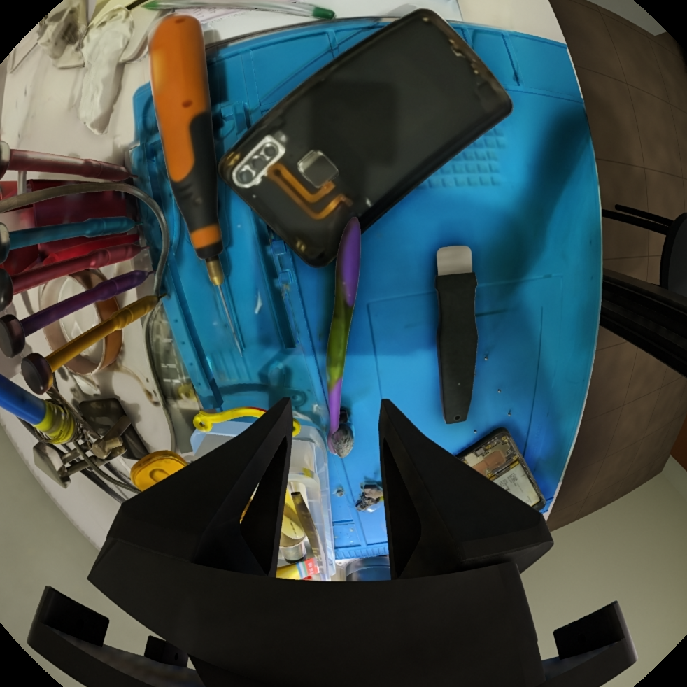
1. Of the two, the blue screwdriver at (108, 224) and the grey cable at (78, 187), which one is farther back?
The blue screwdriver
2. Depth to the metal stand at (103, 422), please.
21.0 cm
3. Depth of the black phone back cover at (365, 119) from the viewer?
13.2 cm
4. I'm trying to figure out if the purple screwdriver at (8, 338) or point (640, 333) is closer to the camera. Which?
The purple screwdriver at (8, 338)
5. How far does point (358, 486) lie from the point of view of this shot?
23.9 cm
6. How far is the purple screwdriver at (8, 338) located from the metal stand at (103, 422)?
19.5 cm
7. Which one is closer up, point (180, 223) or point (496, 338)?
Point (180, 223)
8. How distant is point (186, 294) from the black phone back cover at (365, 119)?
14.7 cm
